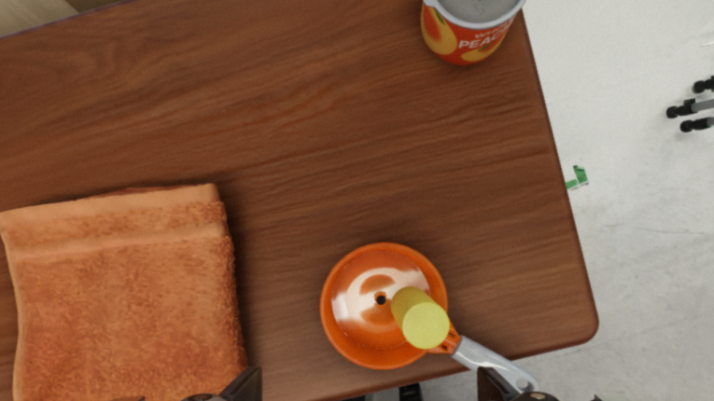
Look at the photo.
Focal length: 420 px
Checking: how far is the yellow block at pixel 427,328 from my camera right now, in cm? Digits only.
25.9
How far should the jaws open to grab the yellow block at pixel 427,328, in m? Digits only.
0.029
